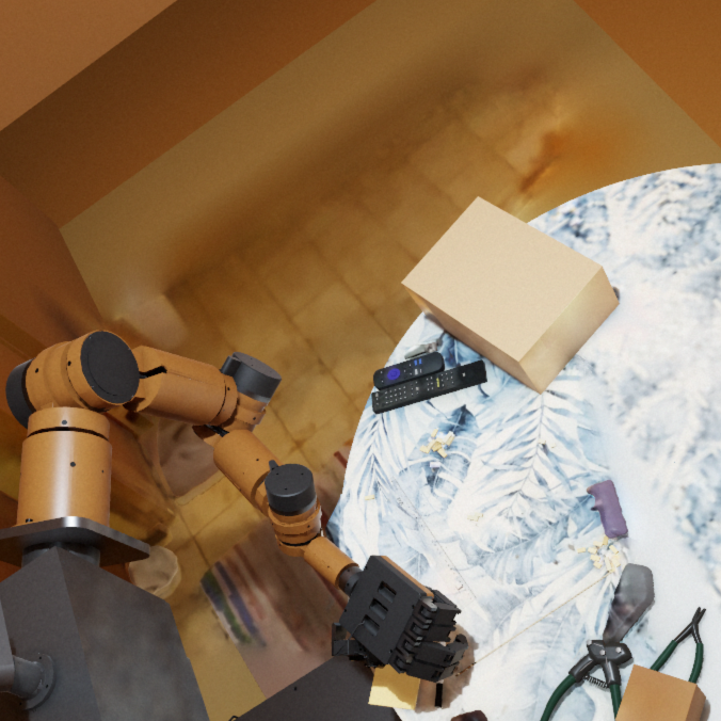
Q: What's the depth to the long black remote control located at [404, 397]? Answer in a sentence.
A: In camera coordinates, the long black remote control located at [404, 397] has a depth of 1.97 m.
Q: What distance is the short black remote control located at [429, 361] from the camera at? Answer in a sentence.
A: The range from the camera to the short black remote control located at [429, 361] is 1.98 m.
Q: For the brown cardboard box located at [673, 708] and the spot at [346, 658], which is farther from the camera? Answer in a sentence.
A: Between the brown cardboard box located at [673, 708] and the spot at [346, 658], the object deeper in the scene is the spot at [346, 658].
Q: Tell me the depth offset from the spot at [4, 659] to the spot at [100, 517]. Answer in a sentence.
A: The spot at [100, 517] sits deeper in the scene than the spot at [4, 659], by 0.41 m.
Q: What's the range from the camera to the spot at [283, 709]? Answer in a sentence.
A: The spot at [283, 709] is at a depth of 2.20 m.
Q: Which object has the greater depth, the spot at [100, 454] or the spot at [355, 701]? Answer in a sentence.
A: Of the spot at [100, 454] and the spot at [355, 701], the more remote from the camera is the spot at [355, 701].
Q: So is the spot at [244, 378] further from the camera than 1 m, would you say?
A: yes
